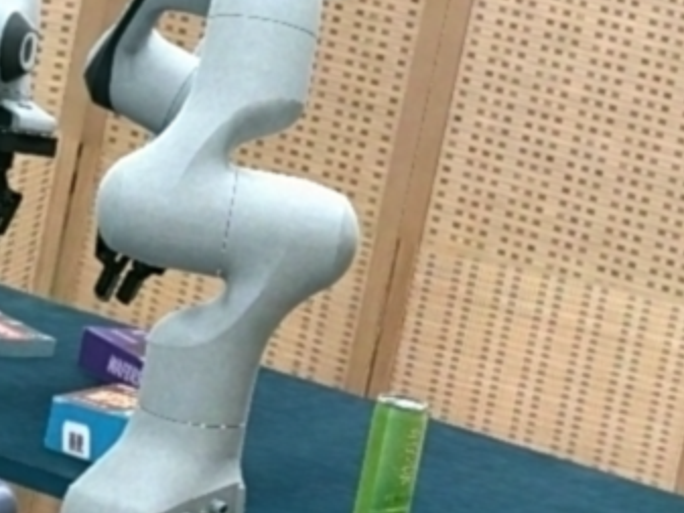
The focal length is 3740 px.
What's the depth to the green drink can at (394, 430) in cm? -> Looks like 390 cm.
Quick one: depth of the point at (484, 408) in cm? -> The depth is 487 cm.
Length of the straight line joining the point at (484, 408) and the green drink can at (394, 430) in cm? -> Roughly 98 cm in a straight line.
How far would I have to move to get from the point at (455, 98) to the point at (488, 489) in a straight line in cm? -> Best guess: 79 cm.
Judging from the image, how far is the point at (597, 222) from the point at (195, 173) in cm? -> Just about 124 cm.
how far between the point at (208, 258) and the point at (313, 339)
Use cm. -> ~138 cm
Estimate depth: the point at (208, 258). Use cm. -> It's about 362 cm away.
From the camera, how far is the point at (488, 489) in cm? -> Somewhere near 423 cm.
